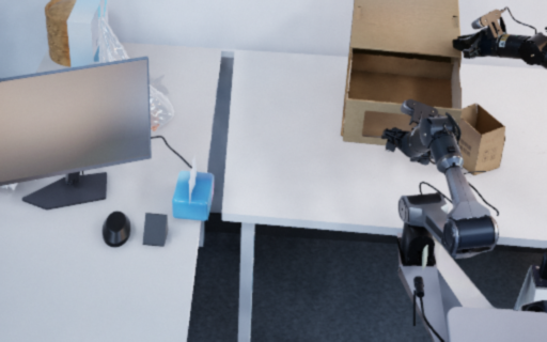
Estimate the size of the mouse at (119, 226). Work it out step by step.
True size ≈ 8.0 cm
Edge pixels: (104, 241), (128, 218)
Size in the image = √((128 − 104)² + (241 − 218)²) = 33 px
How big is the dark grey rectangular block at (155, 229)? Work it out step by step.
True size ≈ 7.3 cm
Edge pixels: (154, 245), (157, 213)
Size in the image = √((157 − 154)² + (245 − 213)²) = 32 px
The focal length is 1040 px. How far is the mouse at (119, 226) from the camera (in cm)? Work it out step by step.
Depth = focal length × true size / size in the image = 1040 × 8.0 / 33 = 252.1 cm
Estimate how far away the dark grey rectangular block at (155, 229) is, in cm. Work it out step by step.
Depth = focal length × true size / size in the image = 1040 × 7.3 / 32 = 237.2 cm
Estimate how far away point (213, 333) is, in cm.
318.4
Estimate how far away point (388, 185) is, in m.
2.62
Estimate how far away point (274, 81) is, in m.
2.97
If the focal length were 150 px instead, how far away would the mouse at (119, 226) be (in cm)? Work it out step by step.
Depth = focal length × true size / size in the image = 150 × 8.0 / 33 = 36.4 cm
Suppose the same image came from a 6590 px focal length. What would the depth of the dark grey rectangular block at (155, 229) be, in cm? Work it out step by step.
Depth = focal length × true size / size in the image = 6590 × 7.3 / 32 = 1503.3 cm
